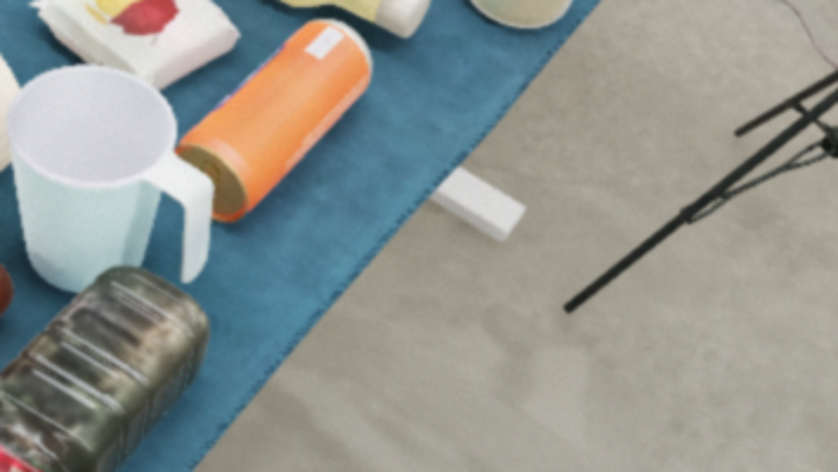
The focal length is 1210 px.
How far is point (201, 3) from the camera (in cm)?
77.5
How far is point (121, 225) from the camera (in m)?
0.609
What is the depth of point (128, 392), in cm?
55.6
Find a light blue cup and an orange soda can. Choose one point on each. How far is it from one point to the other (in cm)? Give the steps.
Light blue cup: at (102, 175), depth: about 67.2 cm
Orange soda can: at (317, 79), depth: about 72.4 cm
Offset across the image: about 13.1 cm
Depth offset = 72.4 - 67.2 = 5.2 cm
Total distance = sqrt(offset across the image^2 + depth offset^2) = sqrt(13.1^2 + 5.2^2) = 14.1 cm
